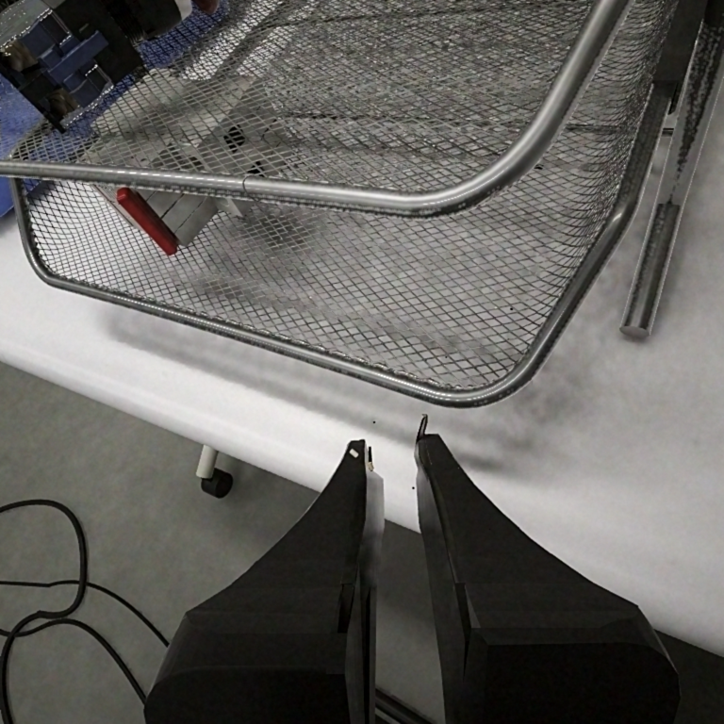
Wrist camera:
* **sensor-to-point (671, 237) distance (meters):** 0.170
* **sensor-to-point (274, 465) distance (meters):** 0.197
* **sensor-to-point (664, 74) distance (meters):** 0.119
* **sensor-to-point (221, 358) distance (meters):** 0.224
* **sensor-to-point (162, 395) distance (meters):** 0.226
